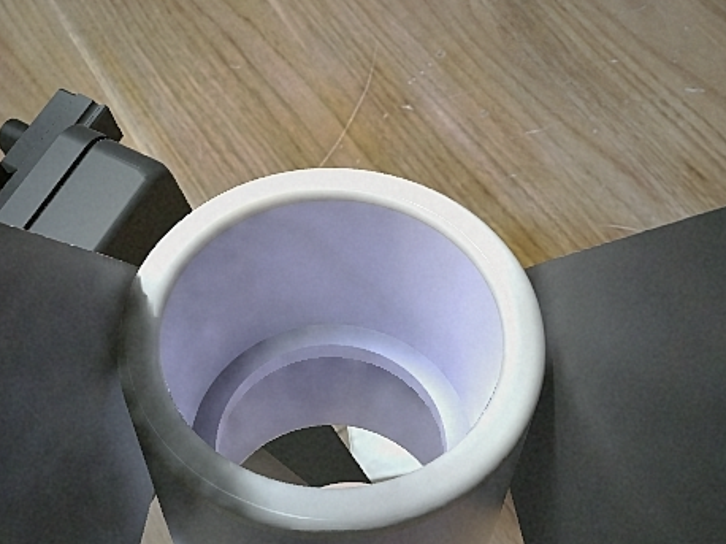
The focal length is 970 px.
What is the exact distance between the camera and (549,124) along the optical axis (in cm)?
49.8

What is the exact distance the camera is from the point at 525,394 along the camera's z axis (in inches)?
2.86

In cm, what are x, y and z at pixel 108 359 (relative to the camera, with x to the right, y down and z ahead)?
(-1.9, 0.7, 7.3)

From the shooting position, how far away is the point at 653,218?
18.44 inches

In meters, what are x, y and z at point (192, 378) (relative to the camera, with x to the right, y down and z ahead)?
(-0.016, 0.010, 0.090)

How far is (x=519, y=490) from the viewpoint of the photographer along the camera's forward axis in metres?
0.088

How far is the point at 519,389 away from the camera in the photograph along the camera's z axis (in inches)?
2.87

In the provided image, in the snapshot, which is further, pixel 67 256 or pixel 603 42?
pixel 603 42

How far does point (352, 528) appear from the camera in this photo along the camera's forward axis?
0.219 ft

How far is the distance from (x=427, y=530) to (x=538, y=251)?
1.330 feet

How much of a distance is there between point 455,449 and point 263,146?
17.79 inches

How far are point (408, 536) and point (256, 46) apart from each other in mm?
497

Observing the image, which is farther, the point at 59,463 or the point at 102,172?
the point at 102,172

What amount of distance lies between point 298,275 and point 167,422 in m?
0.026

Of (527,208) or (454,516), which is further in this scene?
(527,208)

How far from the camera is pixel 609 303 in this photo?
62 mm

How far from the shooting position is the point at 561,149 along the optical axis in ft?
1.609
